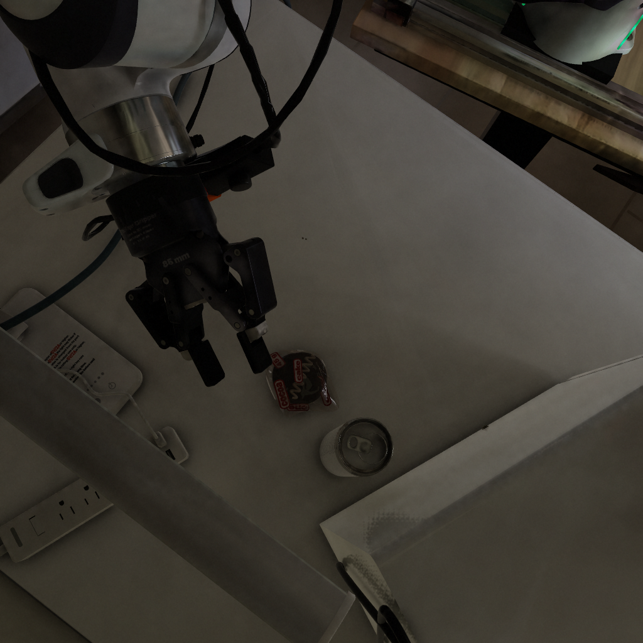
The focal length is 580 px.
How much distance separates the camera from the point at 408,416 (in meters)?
0.72

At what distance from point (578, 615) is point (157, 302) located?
40.1 cm

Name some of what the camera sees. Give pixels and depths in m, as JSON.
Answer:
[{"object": "brown wrapped snack", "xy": [307, 373], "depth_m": 0.685}, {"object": "white power strip", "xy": [56, 508], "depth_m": 0.623}, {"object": "dark blue power cable", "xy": [58, 296], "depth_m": 0.624}, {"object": "desk lamp", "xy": [32, 353], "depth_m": 0.323}]

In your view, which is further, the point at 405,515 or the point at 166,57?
the point at 405,515

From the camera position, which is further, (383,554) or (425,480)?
(425,480)

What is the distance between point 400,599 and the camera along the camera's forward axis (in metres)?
0.38

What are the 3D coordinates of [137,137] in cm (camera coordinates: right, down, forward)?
(-13.3, -13.3, 42.3)

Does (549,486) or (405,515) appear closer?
(549,486)

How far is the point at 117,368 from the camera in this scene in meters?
0.68

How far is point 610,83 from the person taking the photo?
0.84 meters

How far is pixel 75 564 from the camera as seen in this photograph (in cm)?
63.9

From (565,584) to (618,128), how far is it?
721 mm

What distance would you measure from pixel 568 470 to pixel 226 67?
69.1 cm

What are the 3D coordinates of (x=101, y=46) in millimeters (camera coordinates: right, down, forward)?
(-122, -152, 323)

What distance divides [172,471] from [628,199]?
5.847 feet

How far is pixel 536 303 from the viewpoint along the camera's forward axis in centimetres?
78.3

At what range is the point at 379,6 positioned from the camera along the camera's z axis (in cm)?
86.1

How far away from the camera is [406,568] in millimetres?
382
